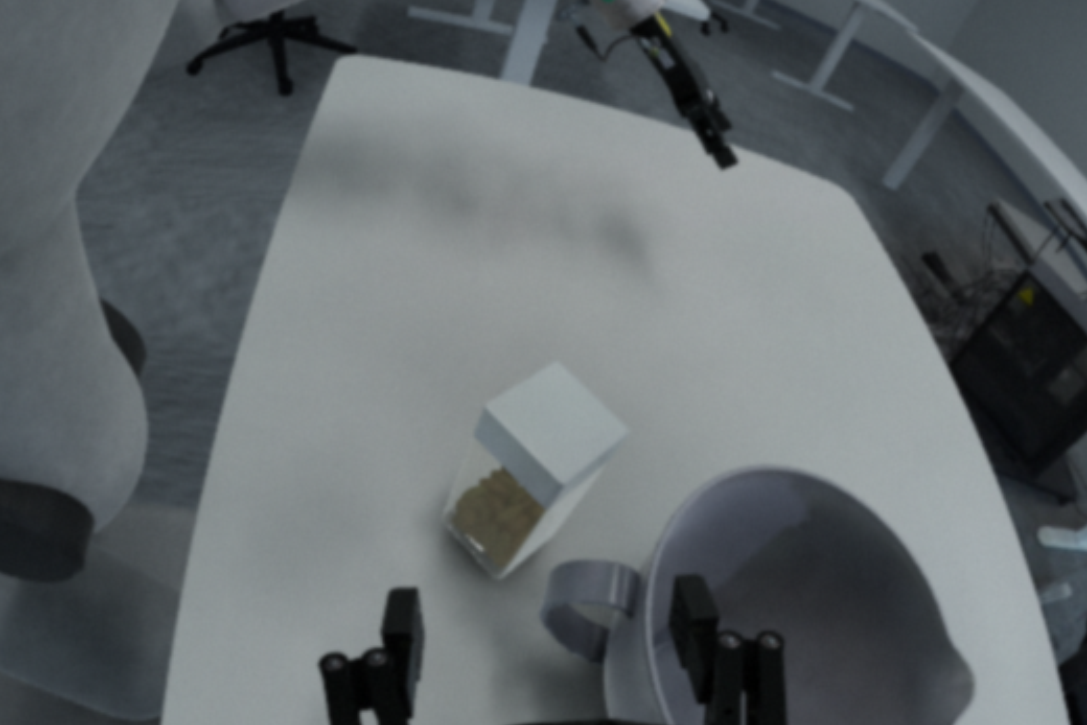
Q1. What does the white lid measure across?
A1. 6.0 cm

Q2. What is the distance between the camera and the white lid?
A2. 33.3 cm

